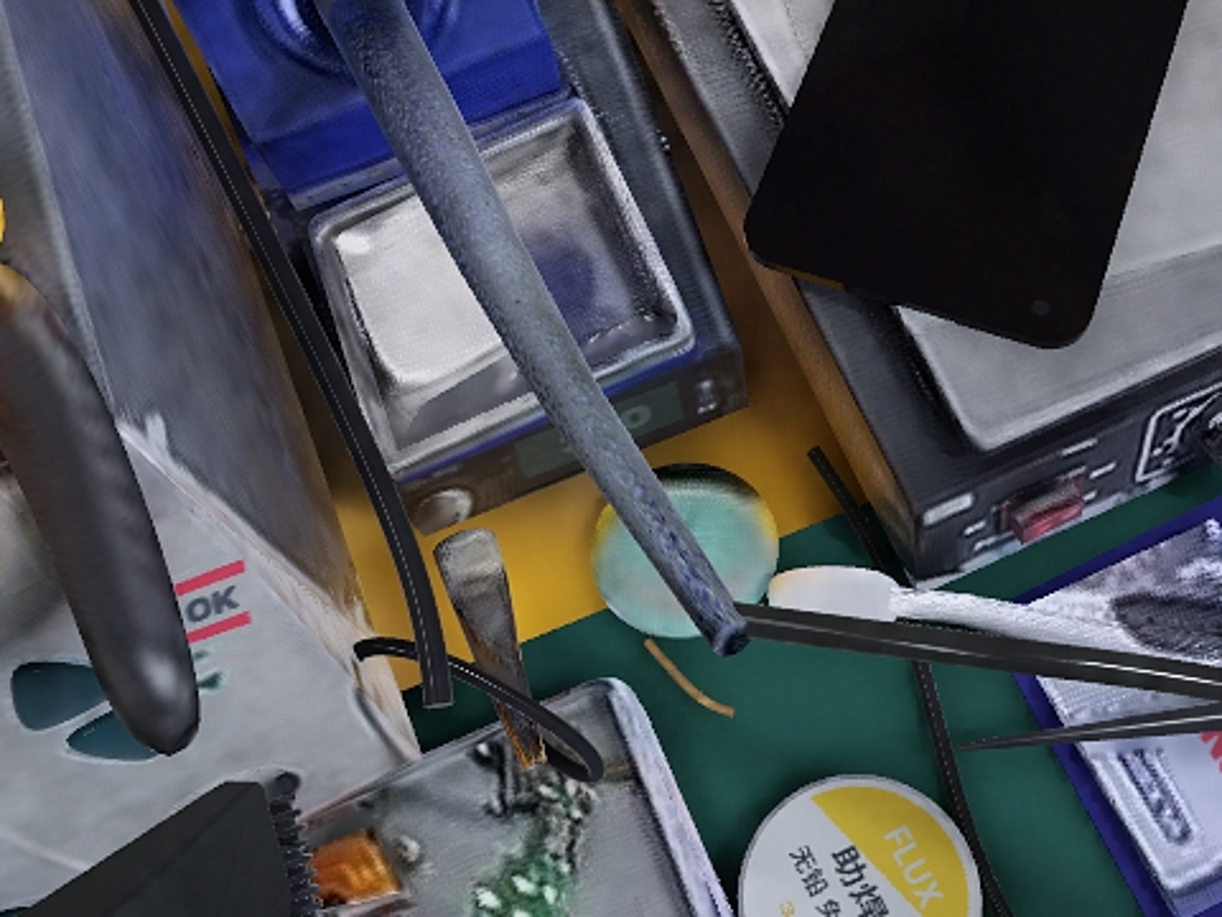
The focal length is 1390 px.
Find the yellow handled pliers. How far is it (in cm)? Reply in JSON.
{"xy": [120, 559], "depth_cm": 17.8}
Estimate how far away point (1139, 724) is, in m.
0.283
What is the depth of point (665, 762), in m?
0.294
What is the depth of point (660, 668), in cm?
31.3
